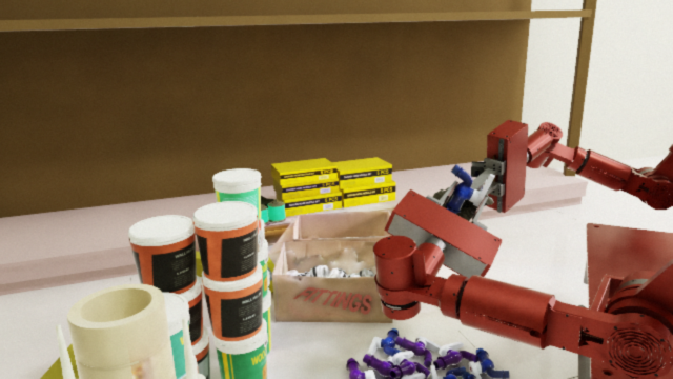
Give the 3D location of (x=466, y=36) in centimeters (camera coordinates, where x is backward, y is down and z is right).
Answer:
(-208.1, -62.6, 53.1)

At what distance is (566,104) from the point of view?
2.415 meters

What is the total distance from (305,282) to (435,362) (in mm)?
346

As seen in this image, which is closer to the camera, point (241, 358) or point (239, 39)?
point (241, 358)

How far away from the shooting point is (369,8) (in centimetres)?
192.3

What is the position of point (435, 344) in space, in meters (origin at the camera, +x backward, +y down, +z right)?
(-1.125, 0.343, 0.220)

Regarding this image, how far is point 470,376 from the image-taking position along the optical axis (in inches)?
39.61

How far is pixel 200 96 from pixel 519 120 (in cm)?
138.9

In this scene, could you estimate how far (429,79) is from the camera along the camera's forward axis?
6.837 feet

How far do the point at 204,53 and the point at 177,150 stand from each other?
1.177ft

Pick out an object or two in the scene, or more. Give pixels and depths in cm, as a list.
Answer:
- yellow box (298,191): 166.6 cm

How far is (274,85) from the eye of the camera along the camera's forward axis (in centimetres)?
189.1

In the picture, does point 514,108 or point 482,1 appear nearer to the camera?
point 482,1

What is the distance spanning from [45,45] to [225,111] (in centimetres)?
59.9

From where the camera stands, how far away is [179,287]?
903 millimetres

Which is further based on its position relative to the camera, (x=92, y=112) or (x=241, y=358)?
(x=92, y=112)

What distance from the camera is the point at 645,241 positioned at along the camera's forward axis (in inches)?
40.06

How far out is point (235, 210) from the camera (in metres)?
0.928
